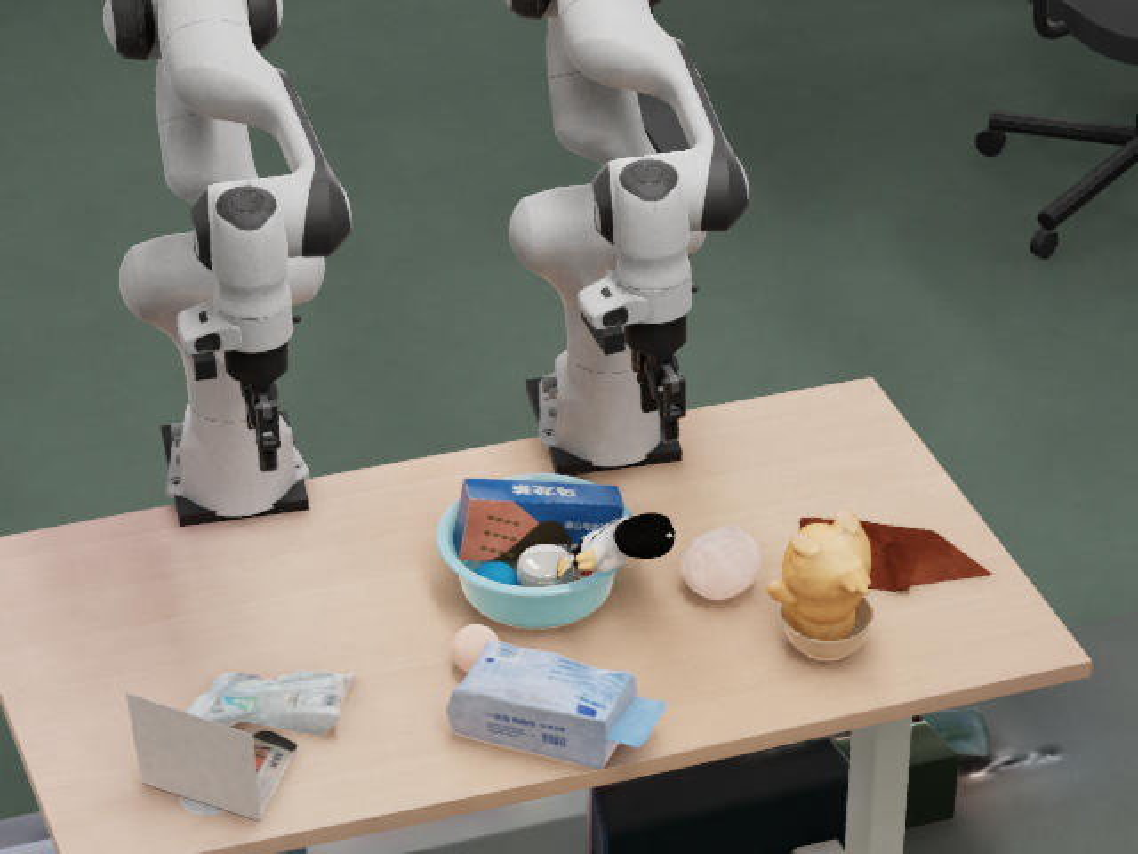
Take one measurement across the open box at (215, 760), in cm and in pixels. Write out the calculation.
Physical size ≈ 18.4 cm
Opposite edges: (133, 734), (280, 781)
Size in pixels = √((280 − 133)² + (781 − 734)²) = 154 px
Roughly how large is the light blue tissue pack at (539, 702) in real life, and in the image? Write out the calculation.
Physical size ≈ 23.6 cm
Opposite edges: (458, 683), (652, 729)
Size in pixels = √((652 − 458)² + (729 − 683)²) = 199 px
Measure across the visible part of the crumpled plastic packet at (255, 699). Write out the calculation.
Physical size ≈ 17.4 cm
Opposite edges: (199, 696), (341, 704)
Size in pixels = √((341 − 199)² + (704 − 696)²) = 142 px
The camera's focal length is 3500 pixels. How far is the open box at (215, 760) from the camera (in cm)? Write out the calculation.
Depth = focal length × physical size / size in pixels = 3500 × 18.4 / 154 = 418.2 cm
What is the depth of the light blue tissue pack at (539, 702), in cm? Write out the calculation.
Depth = focal length × physical size / size in pixels = 3500 × 23.6 / 199 = 415.1 cm
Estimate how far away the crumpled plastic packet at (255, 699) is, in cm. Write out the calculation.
Depth = focal length × physical size / size in pixels = 3500 × 17.4 / 142 = 428.9 cm
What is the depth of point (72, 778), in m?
4.16
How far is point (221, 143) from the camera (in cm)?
436.4
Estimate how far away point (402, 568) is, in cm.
447.4
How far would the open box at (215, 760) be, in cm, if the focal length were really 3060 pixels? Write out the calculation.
Depth = focal length × physical size / size in pixels = 3060 × 18.4 / 154 = 365.6 cm
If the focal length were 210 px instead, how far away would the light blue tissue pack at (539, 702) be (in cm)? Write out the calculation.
Depth = focal length × physical size / size in pixels = 210 × 23.6 / 199 = 24.9 cm
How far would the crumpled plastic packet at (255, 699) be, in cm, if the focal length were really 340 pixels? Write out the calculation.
Depth = focal length × physical size / size in pixels = 340 × 17.4 / 142 = 41.7 cm
